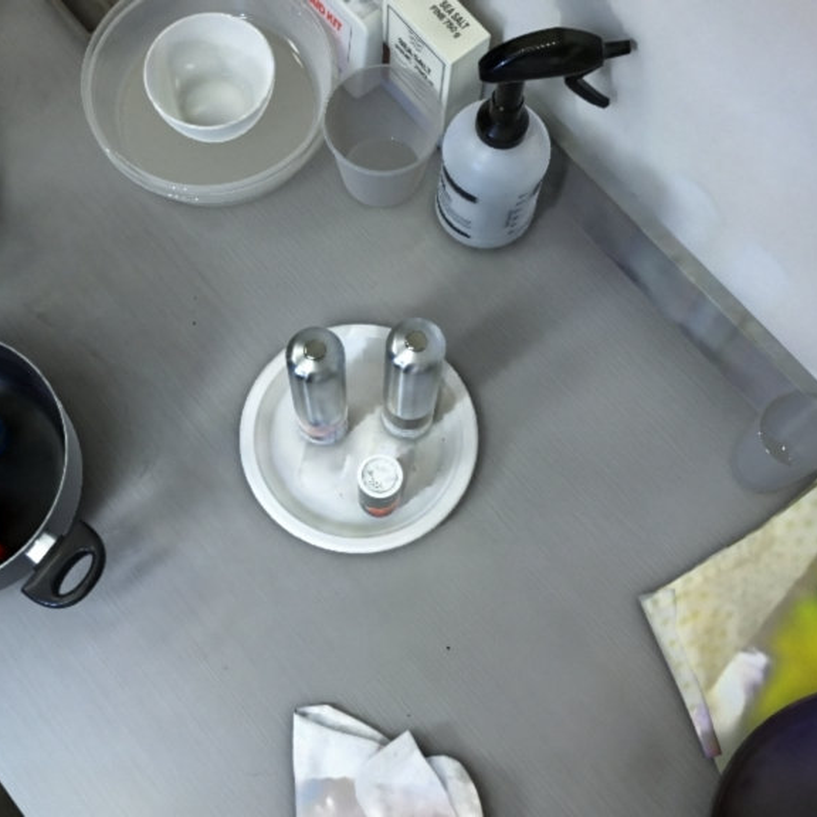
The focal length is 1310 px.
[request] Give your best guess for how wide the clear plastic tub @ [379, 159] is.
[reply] 0.12 m
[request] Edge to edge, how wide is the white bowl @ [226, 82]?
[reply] 0.13 m
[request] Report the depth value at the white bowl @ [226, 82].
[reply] 1.36 m
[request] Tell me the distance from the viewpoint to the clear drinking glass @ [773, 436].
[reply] 1.25 m
